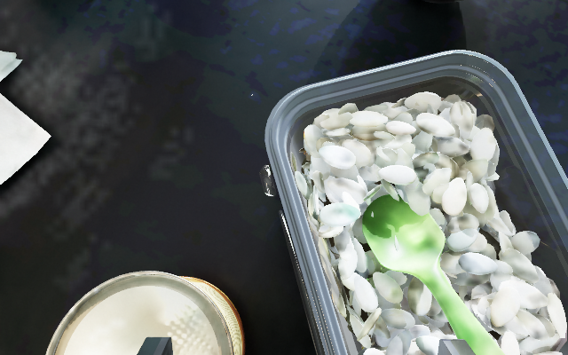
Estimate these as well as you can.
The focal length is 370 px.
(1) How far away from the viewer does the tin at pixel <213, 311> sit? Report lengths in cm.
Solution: 17.4 centimeters, roughly.
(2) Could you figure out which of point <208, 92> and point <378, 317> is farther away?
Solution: Point <208, 92> is more distant.
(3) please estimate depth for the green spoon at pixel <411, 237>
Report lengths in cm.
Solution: 20.5 centimeters.
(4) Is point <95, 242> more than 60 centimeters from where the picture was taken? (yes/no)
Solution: No.
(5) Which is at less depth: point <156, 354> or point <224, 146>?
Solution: I'd say point <156, 354>.
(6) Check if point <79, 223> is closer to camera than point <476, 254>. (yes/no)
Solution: No.
